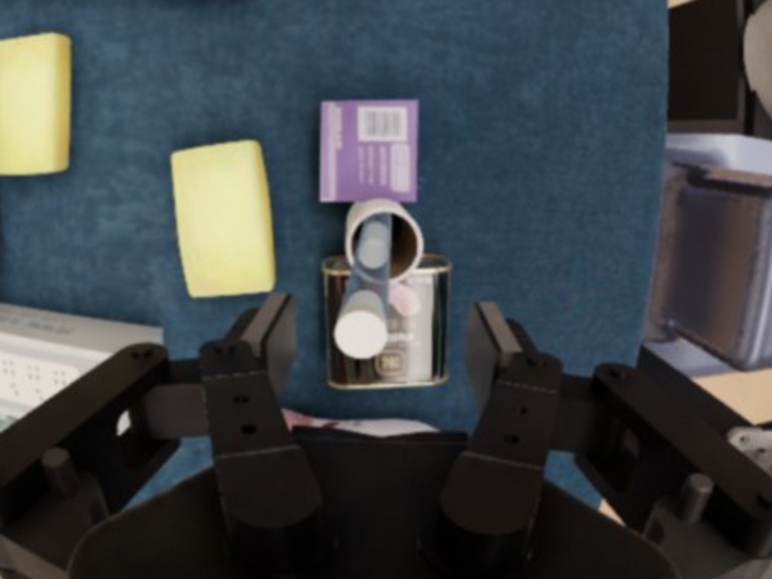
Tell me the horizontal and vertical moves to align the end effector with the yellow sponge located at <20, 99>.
Left: 28.3 centimeters and up: 9.4 centimeters
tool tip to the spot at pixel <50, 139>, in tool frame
Left: 25.4 centimeters, up: 6.0 centimeters and forward: 20.0 centimeters
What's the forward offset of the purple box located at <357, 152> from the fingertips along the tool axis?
About 21.0 centimeters
